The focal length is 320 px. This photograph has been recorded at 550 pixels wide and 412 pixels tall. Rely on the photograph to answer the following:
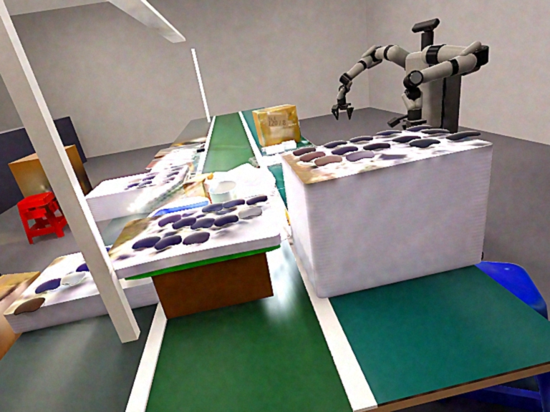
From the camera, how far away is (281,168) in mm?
2036

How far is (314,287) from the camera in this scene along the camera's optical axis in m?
0.878

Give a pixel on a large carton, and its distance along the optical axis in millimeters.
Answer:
[273,128], 2555 millimeters

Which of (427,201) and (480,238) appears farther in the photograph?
(480,238)

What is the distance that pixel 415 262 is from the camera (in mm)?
863

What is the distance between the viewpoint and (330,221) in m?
0.776

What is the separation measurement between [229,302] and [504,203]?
2.841 metres

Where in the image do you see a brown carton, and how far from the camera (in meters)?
(223, 284), 0.865 meters

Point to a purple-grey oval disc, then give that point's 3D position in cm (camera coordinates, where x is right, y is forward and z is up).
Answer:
[351, 158], at (19.6, 82.2, 12.1)

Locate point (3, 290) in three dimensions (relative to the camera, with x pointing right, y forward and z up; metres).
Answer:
(-0.899, 1.068, -0.281)

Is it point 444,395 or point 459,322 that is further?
point 459,322

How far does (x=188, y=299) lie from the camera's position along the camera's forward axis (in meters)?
0.869

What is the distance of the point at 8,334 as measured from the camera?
102.5 cm

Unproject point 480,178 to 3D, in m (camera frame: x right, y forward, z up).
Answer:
(0.507, 0.795, 0.068)

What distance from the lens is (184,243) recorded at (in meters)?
0.837

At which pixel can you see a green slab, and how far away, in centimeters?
(203, 262), 81.5 centimeters

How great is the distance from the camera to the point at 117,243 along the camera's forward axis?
3.027 ft

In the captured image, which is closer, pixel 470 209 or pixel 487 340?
pixel 487 340

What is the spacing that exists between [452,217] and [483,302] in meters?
0.214

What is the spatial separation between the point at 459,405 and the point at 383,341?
945 mm

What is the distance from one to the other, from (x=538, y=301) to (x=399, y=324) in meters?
0.754
